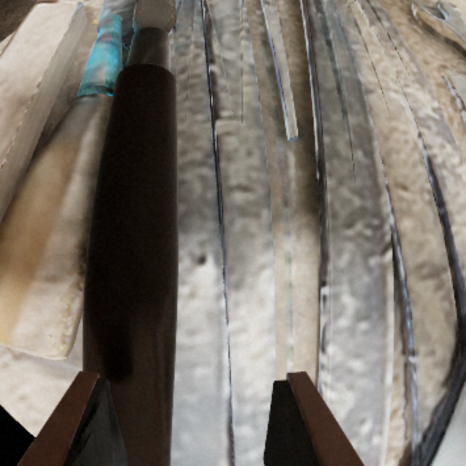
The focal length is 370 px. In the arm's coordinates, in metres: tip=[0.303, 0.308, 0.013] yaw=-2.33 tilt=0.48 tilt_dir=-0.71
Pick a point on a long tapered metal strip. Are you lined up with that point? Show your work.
Long tapered metal strip: pixel (458, 205)
Where the gripper would land: (198, 385)
Offset right in the image ≈ 0.127 m
Offset up in the image ≈ 0.070 m
Image right, in the arm's axes = (cos(yaw), sin(yaw)) = (cos(-2.33), sin(-2.33)) = (-0.688, -0.725)
Image up, in the arm's axes = (-sin(yaw), cos(yaw)) = (0.725, -0.688)
Move = offset right × image right + offset up × image up = 0.127 × (-0.688, -0.725) + 0.070 × (0.725, -0.688) = (-0.037, -0.140) m
Target = tip + move = (0.303, 0.308) + (-0.037, -0.140) = (0.266, 0.168) m
Distance to move = √((-0.037)² + (-0.140)²) = 0.145 m
Lined up (within 0.02 m)? 0.145 ≥ 0.02, so no
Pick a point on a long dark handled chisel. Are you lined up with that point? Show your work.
Long dark handled chisel: pixel (137, 317)
Where the gripper would land: (198, 385)
Offset right in the image ≈ -0.018 m
Offset up in the image ≈ 0.025 m
Image right, in the arm's axes = (cos(yaw), sin(yaw)) = (cos(-2.33), sin(-2.33)) = (-0.688, -0.725)
Image up, in the arm's axes = (-sin(yaw), cos(yaw)) = (0.725, -0.688)
Move = offset right × image right + offset up × image up = -0.018 × (-0.688, -0.725) + 0.025 × (0.725, -0.688) = (0.031, -0.004) m
Target = tip + move = (0.303, 0.308) + (0.031, -0.004) = (0.334, 0.304) m
Distance to move = √(0.031² + (-0.004)²) = 0.031 m
Lined up (within 0.02 m)? 0.031 ≥ 0.02, so no
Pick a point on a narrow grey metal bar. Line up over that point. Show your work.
Narrow grey metal bar: pixel (227, 92)
Where the gripper would land: (198, 385)
Offset right in the image ≈ 0.014 m
Offset up in the image ≈ 0.125 m
Image right, in the arm's axes = (cos(yaw), sin(yaw)) = (cos(-2.33), sin(-2.33)) = (-0.688, -0.725)
Image up, in the arm's axes = (-sin(yaw), cos(yaw)) = (0.725, -0.688)
Move = offset right × image right + offset up × image up = 0.014 × (-0.688, -0.725) + 0.125 × (0.725, -0.688) = (0.081, -0.096) m
Target = tip + move = (0.303, 0.308) + (0.081, -0.096) = (0.384, 0.212) m
Distance to move = √(0.081² + (-0.096)²) = 0.126 m
Lined up already (within 0.02 m)? 0.126 ≥ 0.02, so no
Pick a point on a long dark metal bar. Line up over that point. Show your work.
Long dark metal bar: pixel (349, 193)
Where the gripper would land: (198, 385)
Offset right in the image ≈ 0.063 m
Offset up in the image ≈ 0.073 m
Image right, in the arm's axes = (cos(yaw), sin(yaw)) = (cos(-2.33), sin(-2.33)) = (-0.688, -0.725)
Image up, in the arm's axes = (-sin(yaw), cos(yaw)) = (0.725, -0.688)
Move = offset right × image right + offset up × image up = 0.063 × (-0.688, -0.725) + 0.073 × (0.725, -0.688) = (0.010, -0.096) m
Target = tip + move = (0.303, 0.308) + (0.010, -0.096) = (0.313, 0.212) m
Distance to move = √(0.010² + (-0.096)²) = 0.097 m
Lined up already (within 0.02 m)? 0.097 ≥ 0.02, so no
